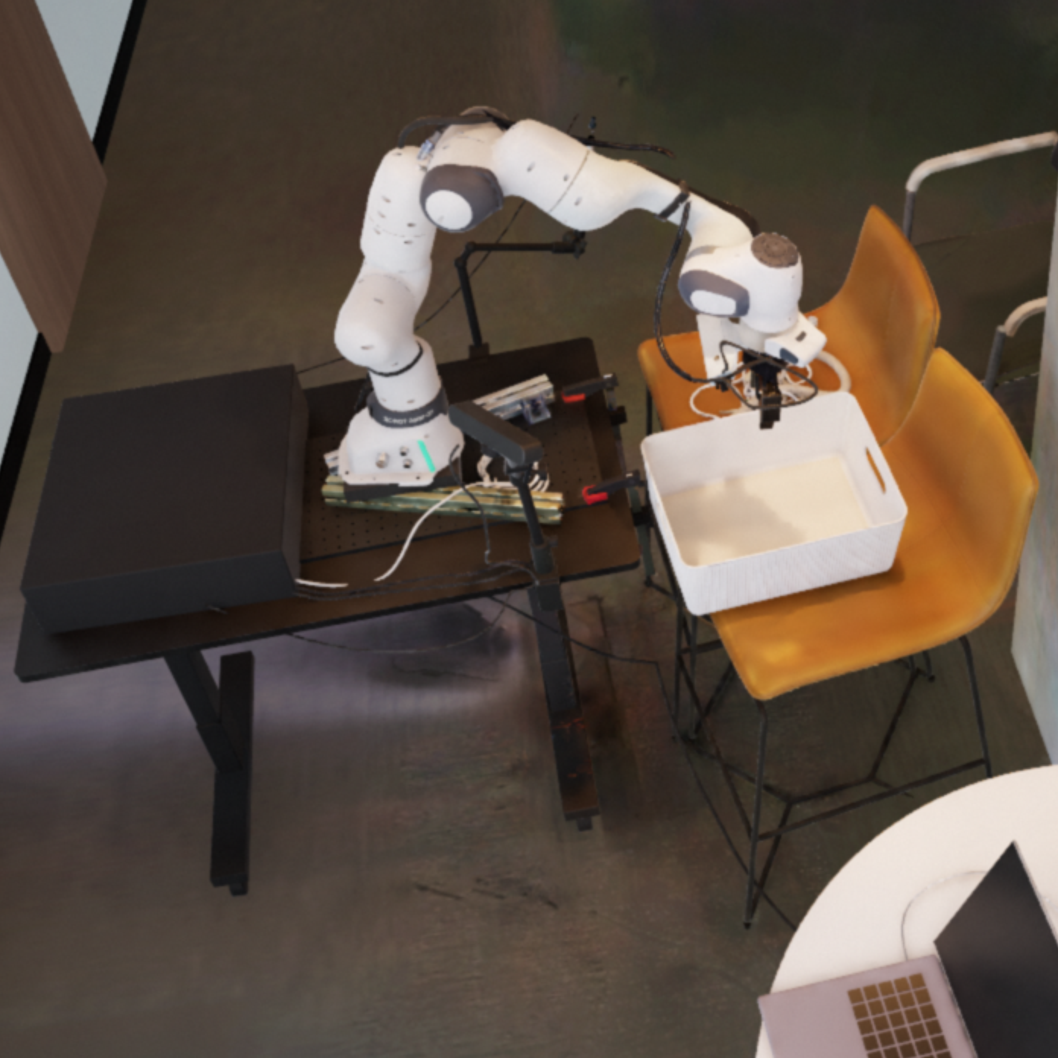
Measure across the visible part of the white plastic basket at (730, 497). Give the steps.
True span ≈ 40.0 cm
Edges: (659, 528), (892, 473)
Span in pixels = √((892 − 659)² + (528 − 473)²) = 239 px
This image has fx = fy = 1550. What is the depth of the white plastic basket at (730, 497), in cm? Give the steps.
Depth = focal length × true span / span in pixels = 1550 × 40.0 / 239 = 259.4 cm
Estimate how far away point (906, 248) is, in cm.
278.8
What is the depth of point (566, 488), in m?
2.70
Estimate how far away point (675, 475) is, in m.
2.74
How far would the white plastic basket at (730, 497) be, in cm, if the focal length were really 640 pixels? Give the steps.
Depth = focal length × true span / span in pixels = 640 × 40.0 / 239 = 107.1 cm
